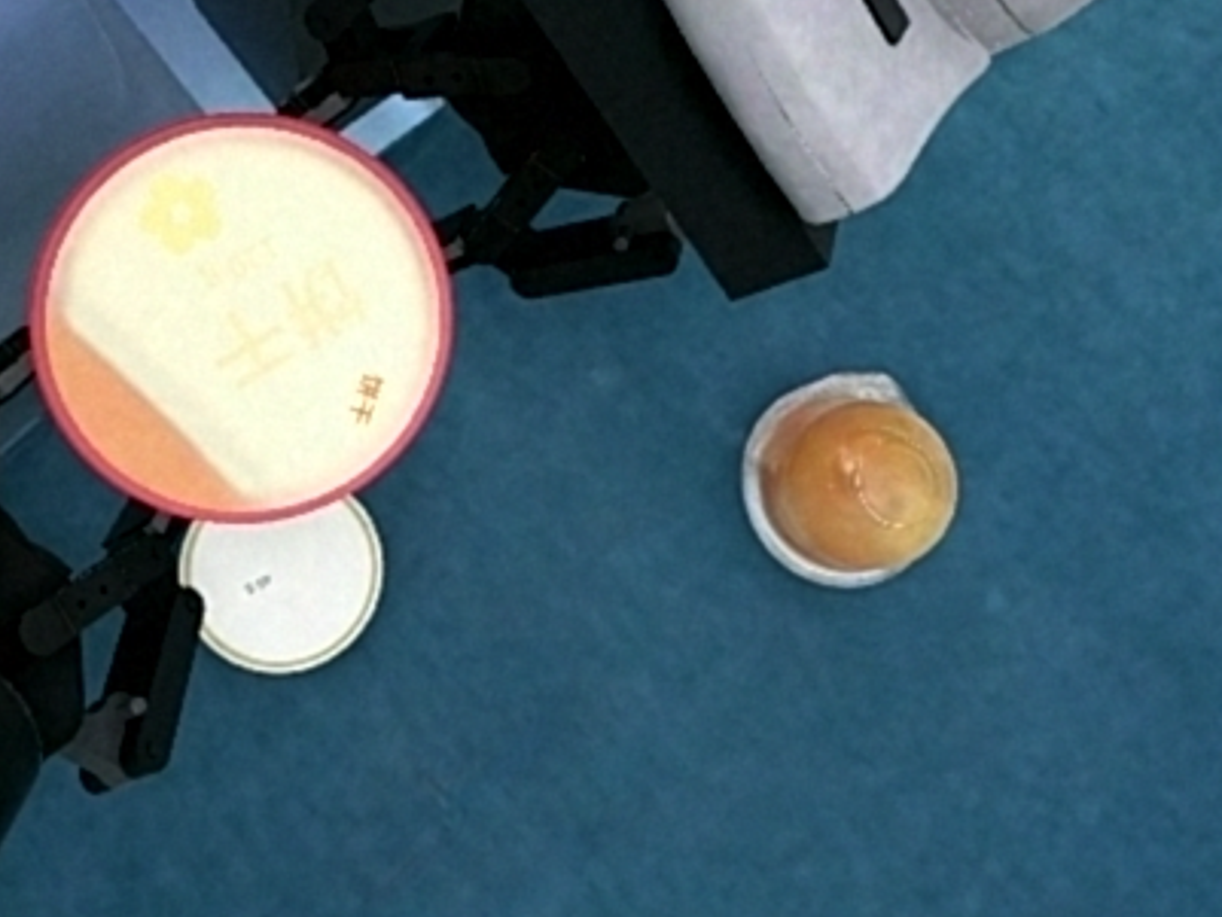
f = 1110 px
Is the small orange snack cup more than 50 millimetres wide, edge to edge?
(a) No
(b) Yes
b
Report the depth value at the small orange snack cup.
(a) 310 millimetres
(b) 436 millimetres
b
